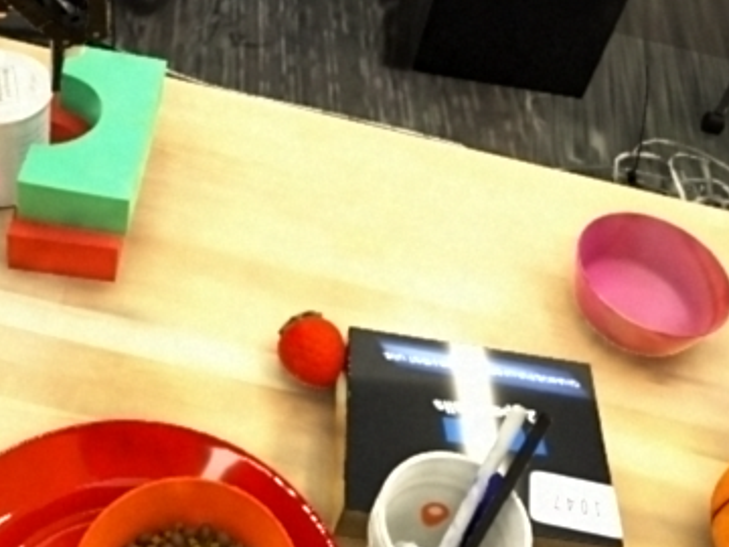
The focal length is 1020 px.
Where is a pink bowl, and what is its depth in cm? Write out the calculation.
Pixel: (636, 310)
Opposite edges: (577, 250), (723, 324)
Size in pixels = √((723 − 577)² + (324 − 250)²) = 164 px
Physical size ≈ 11.7 cm
Distance from the camera = focal length × physical size ÷ size in pixels = 1020 × 11.7 ÷ 164 = 72.8 cm
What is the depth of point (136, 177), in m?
0.69
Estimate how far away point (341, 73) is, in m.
2.56
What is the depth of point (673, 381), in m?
0.75
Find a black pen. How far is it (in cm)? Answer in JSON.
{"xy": [507, 479], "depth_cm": 52.3}
